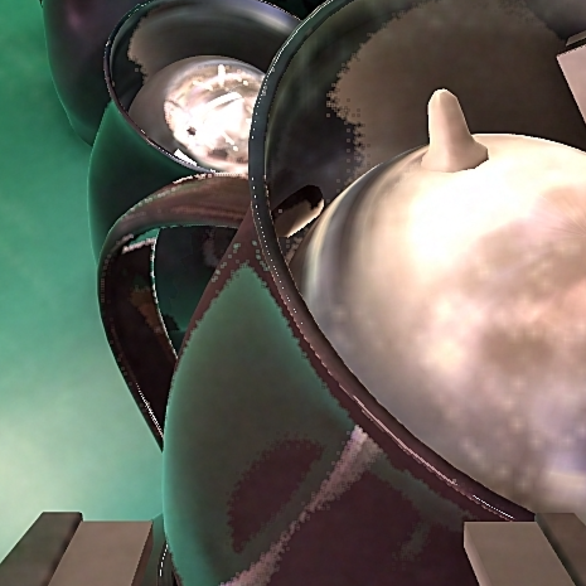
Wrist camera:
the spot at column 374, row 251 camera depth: 0.206 m
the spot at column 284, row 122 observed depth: 0.206 m
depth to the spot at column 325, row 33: 0.210 m
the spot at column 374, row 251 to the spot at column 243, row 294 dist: 0.025 m
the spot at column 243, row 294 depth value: 0.204 m
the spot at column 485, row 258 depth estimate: 0.198 m
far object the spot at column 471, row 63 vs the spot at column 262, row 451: The spot at column 471, row 63
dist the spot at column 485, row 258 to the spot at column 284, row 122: 0.044 m
